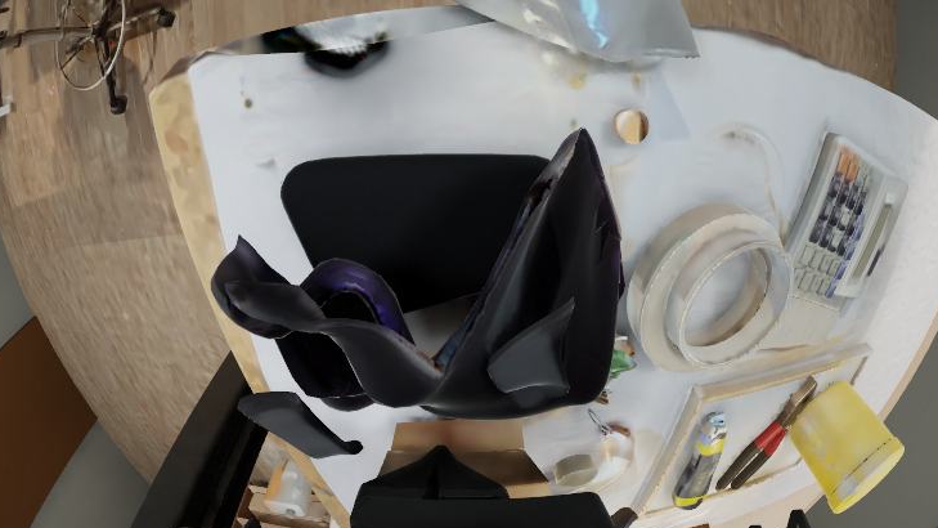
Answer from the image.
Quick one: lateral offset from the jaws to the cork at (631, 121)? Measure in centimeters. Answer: Right: 8.8cm
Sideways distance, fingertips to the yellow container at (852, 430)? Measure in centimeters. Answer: Right: 38.0cm
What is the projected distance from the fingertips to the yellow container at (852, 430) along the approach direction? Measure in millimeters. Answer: 30mm
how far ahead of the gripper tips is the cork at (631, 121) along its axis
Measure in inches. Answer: 0.2in
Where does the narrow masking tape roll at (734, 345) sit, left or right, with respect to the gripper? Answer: Right
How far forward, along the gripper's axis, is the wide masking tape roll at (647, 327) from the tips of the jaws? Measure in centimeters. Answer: 3.3cm
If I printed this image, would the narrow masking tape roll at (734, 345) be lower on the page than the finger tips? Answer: No
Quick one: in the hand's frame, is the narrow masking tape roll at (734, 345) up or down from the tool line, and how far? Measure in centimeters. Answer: Up: 3.7cm
